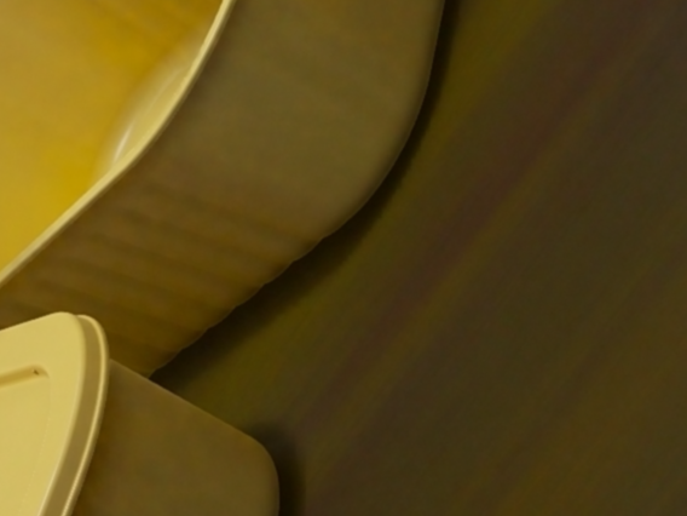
Q1. Camera-to-pixel <215, 287> range in centimeters? No need to be exact.
A1. 87

Q2. Distance of pixel <132, 53> from the lens in centimeters? No need to be exact.
A2. 103

Q3. By how much does the camera's distance to pixel <132, 120> exceed its distance to pixel <168, 436> in centimeters? No need to be exact.
A3. 27

